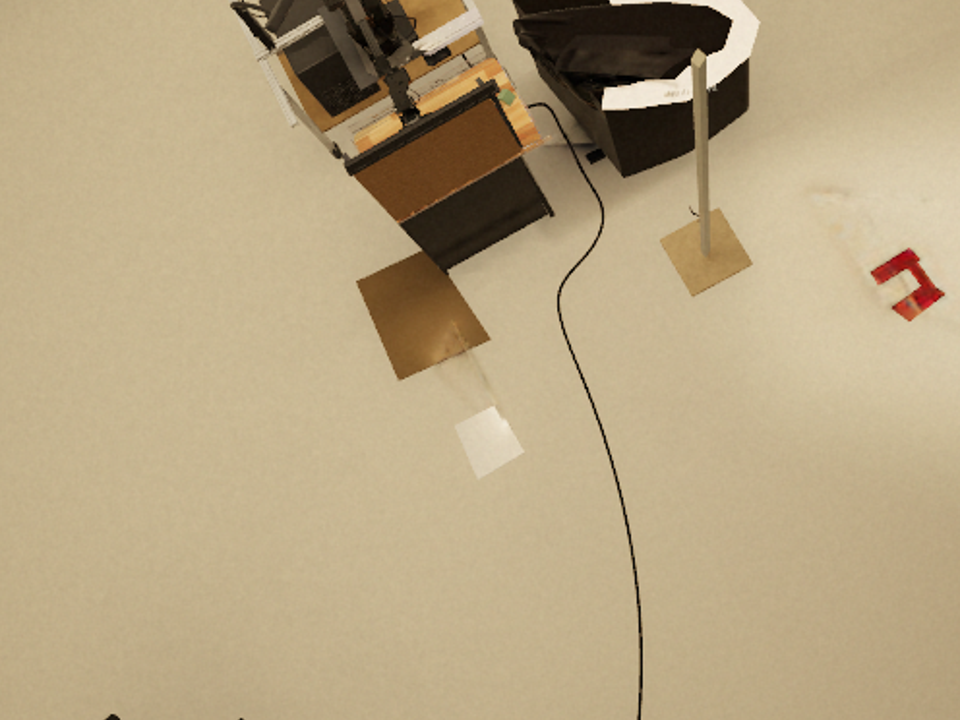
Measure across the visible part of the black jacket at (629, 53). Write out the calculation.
Physical size: about 45.8 cm
Opposite edges: (538, 64), (725, 43)
Size in the image = sqrt((725 - 538)^2 + (64 - 43)^2) = 188 px
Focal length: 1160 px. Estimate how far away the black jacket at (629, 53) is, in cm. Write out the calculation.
Distance from the camera = focal length * physical size / size in the image = 1160 * 45.8 / 188 = 282.6 cm
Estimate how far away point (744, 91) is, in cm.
303.9
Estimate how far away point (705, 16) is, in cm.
271.8
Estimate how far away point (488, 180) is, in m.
2.779
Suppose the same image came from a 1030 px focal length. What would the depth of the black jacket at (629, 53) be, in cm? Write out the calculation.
Distance from the camera = focal length * physical size / size in the image = 1030 * 45.8 / 188 = 250.9 cm
